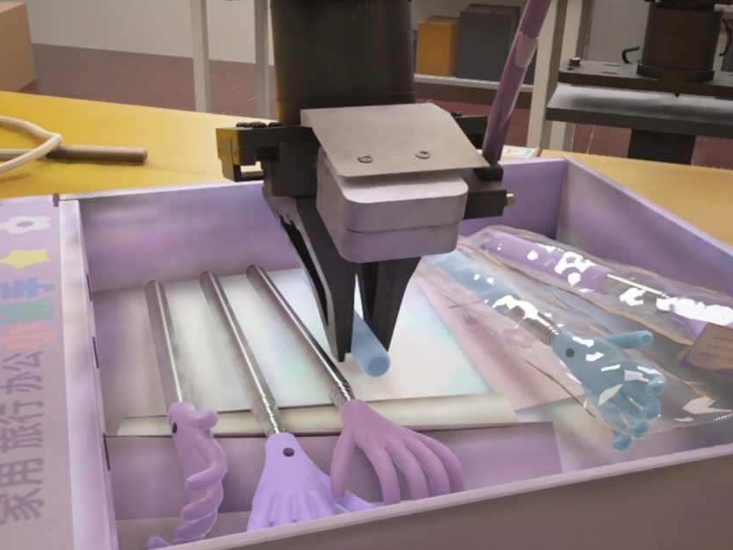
[INFO] the spot at pixel 723,134 z distance from camera: 732 millimetres
[INFO] the white cable seen at 91,155 distance from lens: 635 millimetres
[INFO] direct distance the spot at pixel 450,121–the packed back scratcher seen at 589,364: 101 millimetres
[INFO] the spot at pixel 284,210 distance from the blue cylinder seen at 375,366: 76 millimetres
[INFO] the lilac back scratcher seen at 279,489-to-spot at pixel 284,210 depth gap: 80 millimetres
